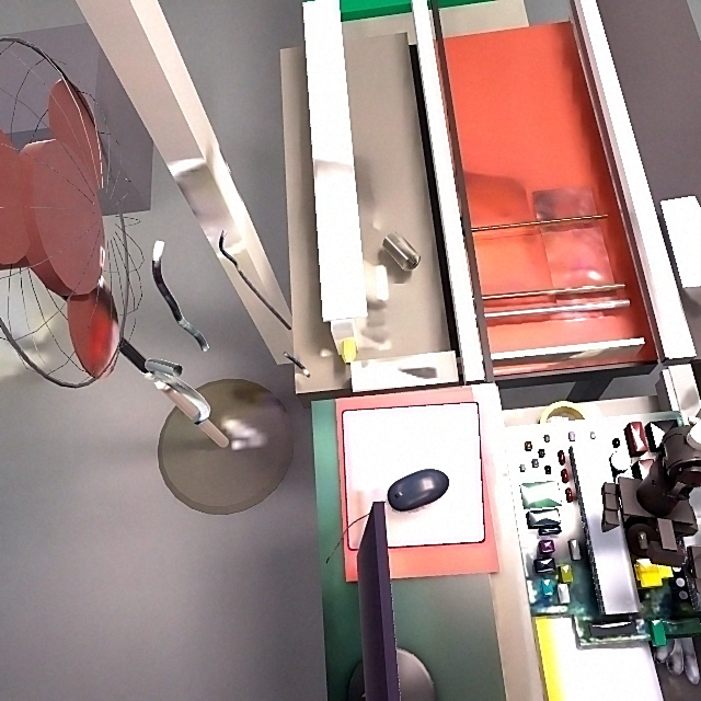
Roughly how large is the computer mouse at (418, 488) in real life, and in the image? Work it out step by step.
Real size ~ 11.6 cm
Edge pixels: (387, 501), (447, 477)
Size in pixels = sqrt((447 - 387)**2 + (501 - 477)**2) = 65 px
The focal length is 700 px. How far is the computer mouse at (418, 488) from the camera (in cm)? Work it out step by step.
Distance from the camera = focal length * real size / size in pixels = 700 * 11.6 / 65 = 124.9 cm
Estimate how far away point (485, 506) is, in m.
1.247
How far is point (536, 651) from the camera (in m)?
1.157
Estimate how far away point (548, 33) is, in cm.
187.7
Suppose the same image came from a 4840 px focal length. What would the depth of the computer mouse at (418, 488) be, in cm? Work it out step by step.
Distance from the camera = focal length * real size / size in pixels = 4840 * 11.6 / 65 = 863.8 cm
